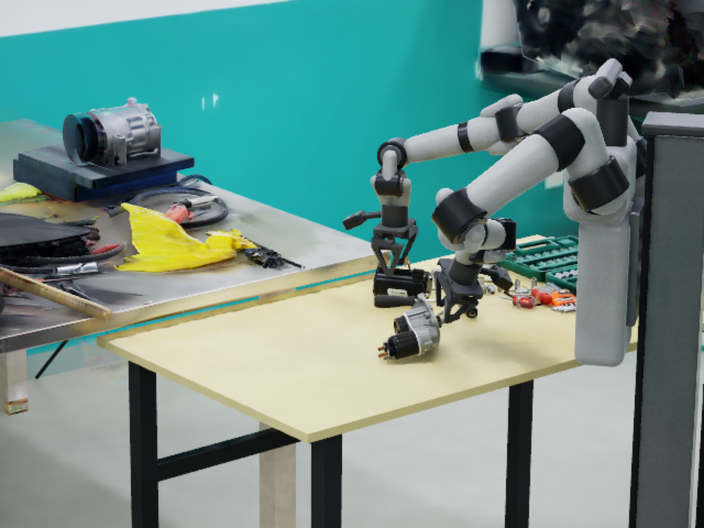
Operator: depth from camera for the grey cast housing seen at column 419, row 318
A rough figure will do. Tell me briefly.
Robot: That's 4.5 metres.
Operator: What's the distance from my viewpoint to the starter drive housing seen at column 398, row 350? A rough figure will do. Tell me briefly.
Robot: Its depth is about 4.4 metres.
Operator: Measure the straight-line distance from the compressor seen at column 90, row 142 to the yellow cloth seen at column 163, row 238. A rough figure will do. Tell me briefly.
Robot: Best guess: 0.5 metres.
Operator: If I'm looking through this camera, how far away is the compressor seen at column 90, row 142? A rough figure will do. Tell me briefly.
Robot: Its depth is about 5.3 metres.
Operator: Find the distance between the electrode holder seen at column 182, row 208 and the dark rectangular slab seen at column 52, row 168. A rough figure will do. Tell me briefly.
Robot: I'd say 0.4 metres.
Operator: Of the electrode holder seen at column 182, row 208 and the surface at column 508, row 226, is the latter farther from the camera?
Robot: No
